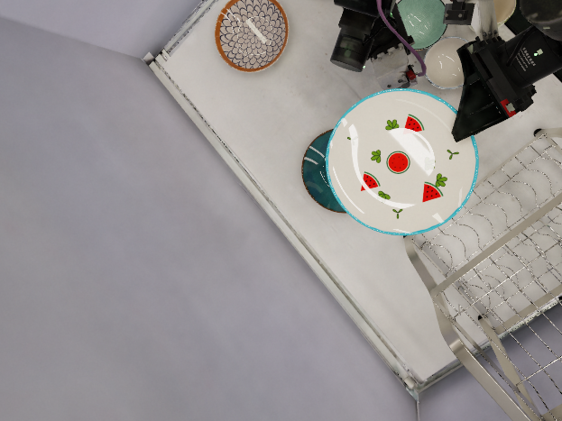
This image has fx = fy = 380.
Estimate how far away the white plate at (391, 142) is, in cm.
51.3
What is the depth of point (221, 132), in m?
1.050
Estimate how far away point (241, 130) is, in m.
1.035
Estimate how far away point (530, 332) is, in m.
0.903
